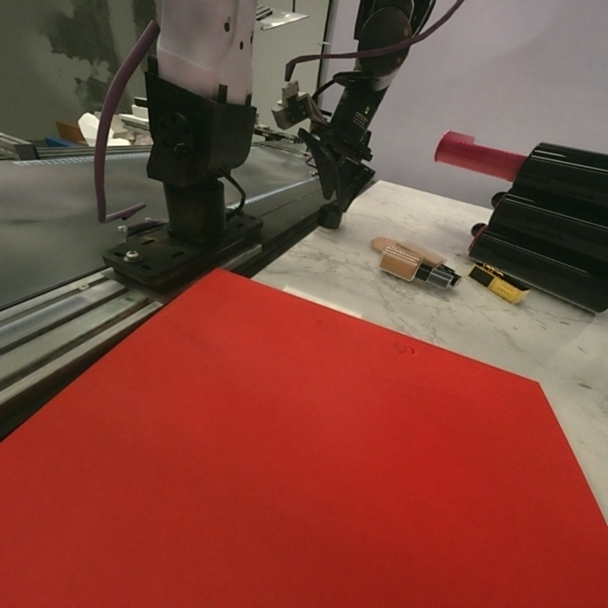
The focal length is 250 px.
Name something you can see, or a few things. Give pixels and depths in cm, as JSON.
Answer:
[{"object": "makeup organizer box", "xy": [560, 240], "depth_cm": 36.4}, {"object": "brown foundation bottle", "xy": [396, 258], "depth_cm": 34.6}]

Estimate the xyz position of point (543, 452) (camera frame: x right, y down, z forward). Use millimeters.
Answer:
(158, 98, 168)

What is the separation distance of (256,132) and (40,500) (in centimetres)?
169.1

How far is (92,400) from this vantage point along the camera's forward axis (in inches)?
5.96

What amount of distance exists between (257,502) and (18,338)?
0.693ft

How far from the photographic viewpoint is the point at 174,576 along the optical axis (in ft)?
0.348

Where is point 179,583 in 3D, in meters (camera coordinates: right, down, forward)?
(-0.051, 0.115, 0.105)

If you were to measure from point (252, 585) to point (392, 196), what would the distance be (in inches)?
33.51

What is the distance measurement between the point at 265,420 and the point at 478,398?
0.160 metres

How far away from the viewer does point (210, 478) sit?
13.1 centimetres

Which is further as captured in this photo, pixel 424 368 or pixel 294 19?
pixel 294 19

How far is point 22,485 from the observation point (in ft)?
0.395

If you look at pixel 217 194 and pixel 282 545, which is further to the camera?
pixel 217 194

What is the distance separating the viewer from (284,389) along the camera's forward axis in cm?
17.3

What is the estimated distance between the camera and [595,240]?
33.8cm

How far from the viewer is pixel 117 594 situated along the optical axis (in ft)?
0.330

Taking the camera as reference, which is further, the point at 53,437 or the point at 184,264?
the point at 184,264

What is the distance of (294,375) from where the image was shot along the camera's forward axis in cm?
18.3
